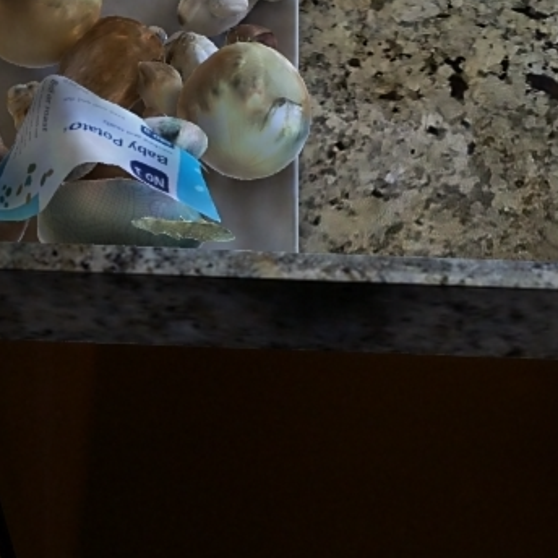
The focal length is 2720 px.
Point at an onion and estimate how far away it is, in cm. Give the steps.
Pixel: (250, 128)
Edge pixels: (212, 53), (282, 168)
Size in the image = sqrt((282 - 212)^2 + (168 - 53)^2) = 135 px
Physical size: about 9.3 cm
Depth = focal length * physical size / size in the image = 2720 * 9.3 / 135 = 187.4 cm
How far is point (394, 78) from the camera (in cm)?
200.5
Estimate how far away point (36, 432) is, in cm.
232.3
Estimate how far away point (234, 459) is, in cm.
271.7
